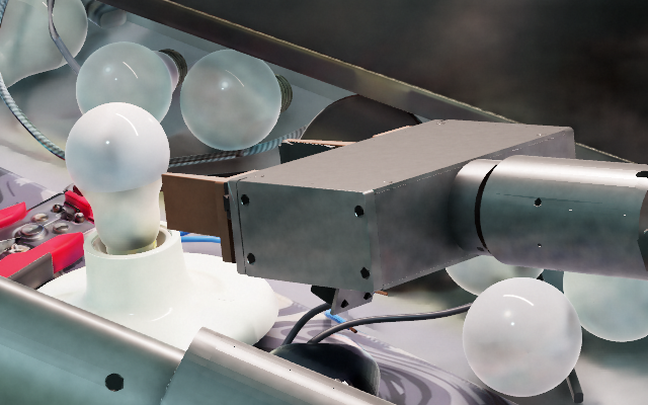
What's farther from the viewpoint: the light bulb at 228,105 or the black wire at 462,310?
light bulb

What's farther from the viewpoint: the surface at 318,176 or the surface at 95,4?
surface at 95,4

What's the depth of the surface at 453,34 in this frame (feet)? Just the number.
4.1

